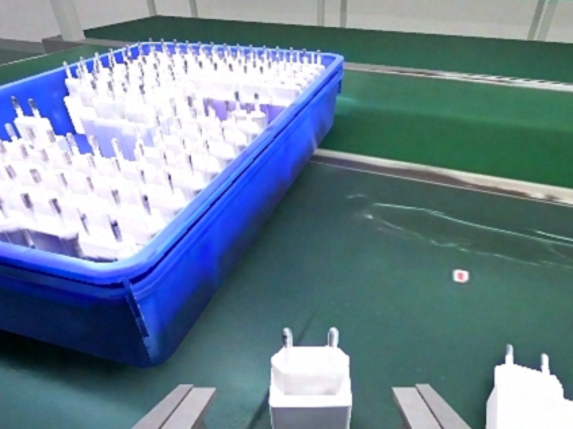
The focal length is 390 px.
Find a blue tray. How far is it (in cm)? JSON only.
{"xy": [241, 214], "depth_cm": 30.2}
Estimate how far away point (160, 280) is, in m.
0.204
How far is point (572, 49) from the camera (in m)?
0.988
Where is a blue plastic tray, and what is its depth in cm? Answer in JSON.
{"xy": [103, 274], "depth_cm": 18.3}
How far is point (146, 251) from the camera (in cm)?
19.6
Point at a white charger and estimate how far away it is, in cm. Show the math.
Position in the image: (295, 421)
Opposite edges: (269, 389), (350, 389)
Size in pixels = 350 − 269 = 81 px
Actual size ≈ 3.7 cm
Depth = focal length × actual size / size in pixels = 390 × 3.7 / 81 = 17.8 cm
